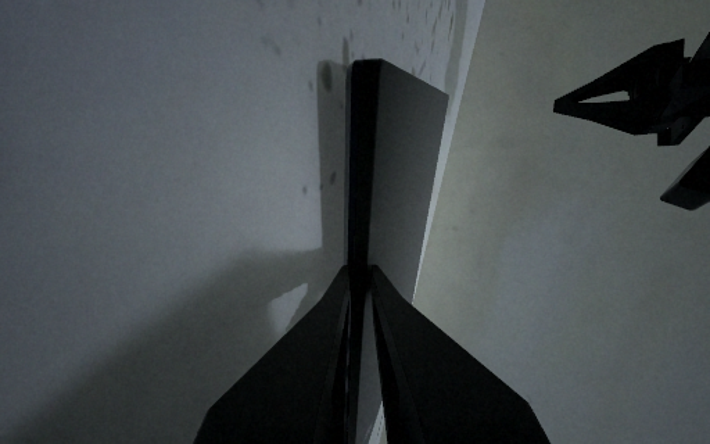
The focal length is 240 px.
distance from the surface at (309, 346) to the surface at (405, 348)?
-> 2.2 centimeters
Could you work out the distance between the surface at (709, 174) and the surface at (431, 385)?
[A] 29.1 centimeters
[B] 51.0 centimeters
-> A
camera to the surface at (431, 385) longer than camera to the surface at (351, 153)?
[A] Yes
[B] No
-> B
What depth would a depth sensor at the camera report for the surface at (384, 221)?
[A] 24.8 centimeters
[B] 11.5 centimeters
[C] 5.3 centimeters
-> B
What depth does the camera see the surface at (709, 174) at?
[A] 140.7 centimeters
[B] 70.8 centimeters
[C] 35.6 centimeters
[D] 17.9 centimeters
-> D
